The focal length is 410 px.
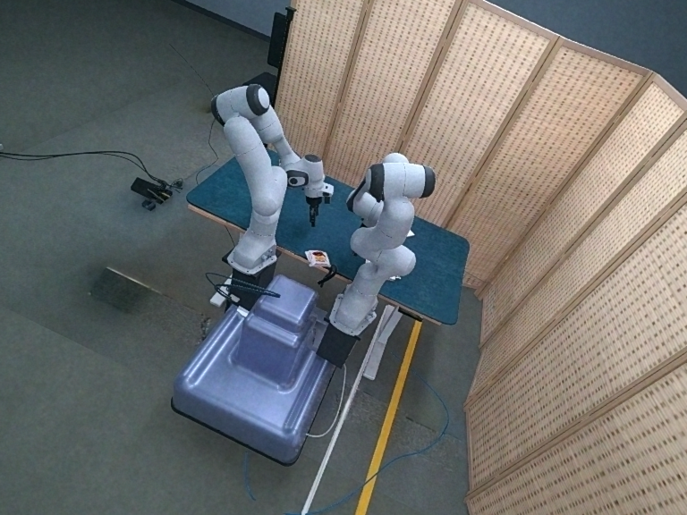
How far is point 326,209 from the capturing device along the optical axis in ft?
7.221

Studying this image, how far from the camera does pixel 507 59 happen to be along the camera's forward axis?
2.172 m

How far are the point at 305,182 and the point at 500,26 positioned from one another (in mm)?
1358

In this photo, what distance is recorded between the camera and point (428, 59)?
2.395 m

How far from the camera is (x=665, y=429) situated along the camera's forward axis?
1.196m

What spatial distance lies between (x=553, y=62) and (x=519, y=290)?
50.28 inches

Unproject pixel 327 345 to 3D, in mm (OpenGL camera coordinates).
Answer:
(-71, -400, -1873)

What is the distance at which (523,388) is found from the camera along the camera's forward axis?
6.322 feet

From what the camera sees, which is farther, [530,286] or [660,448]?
[530,286]

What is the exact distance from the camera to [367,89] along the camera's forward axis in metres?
2.646

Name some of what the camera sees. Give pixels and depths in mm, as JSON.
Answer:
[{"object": "black box", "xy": [141, 184], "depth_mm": 2970}]

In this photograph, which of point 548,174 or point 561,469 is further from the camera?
point 548,174

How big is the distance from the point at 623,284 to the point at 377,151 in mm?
1753

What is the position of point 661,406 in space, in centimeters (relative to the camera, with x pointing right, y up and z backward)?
(93.6, -43.8, -121.5)

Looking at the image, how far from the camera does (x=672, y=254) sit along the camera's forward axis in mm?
1366

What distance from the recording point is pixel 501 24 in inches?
83.54

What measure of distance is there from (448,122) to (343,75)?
0.739 meters

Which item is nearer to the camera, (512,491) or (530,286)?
(512,491)
